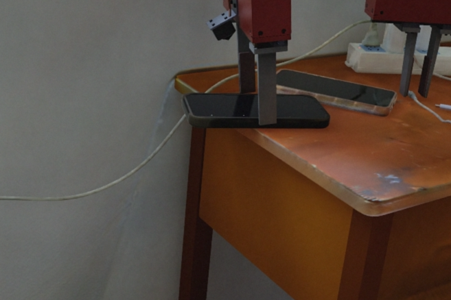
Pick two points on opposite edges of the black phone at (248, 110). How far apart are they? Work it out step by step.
Real span ≈ 17.7 cm
Edge pixels: (183, 110), (327, 111)
Span in the image = √((327 - 183)² + (111 - 110)²) = 144 px
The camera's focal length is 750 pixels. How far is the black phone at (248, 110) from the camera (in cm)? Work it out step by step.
Distance from the camera = focal length × real span / span in the image = 750 × 17.7 / 144 = 92.2 cm
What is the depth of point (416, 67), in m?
1.14
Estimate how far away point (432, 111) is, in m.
0.99
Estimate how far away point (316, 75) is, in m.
1.05
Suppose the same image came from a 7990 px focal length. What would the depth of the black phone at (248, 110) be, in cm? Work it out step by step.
Distance from the camera = focal length × real span / span in the image = 7990 × 17.7 / 144 = 982.1 cm
